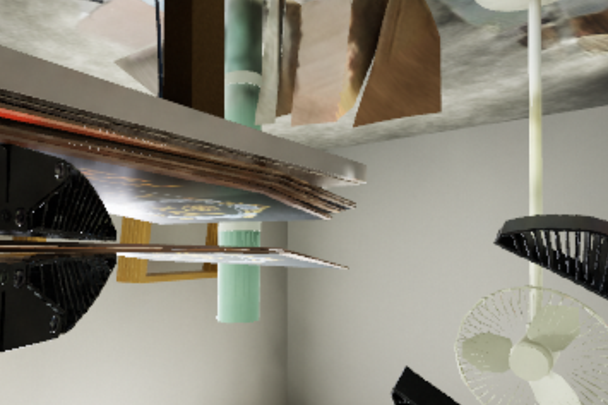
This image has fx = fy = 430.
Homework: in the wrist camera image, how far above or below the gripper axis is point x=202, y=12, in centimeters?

up 25.4 centimetres

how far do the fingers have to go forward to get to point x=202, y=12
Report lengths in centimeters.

approximately 26.6 centimetres

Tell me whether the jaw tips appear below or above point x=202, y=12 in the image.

below

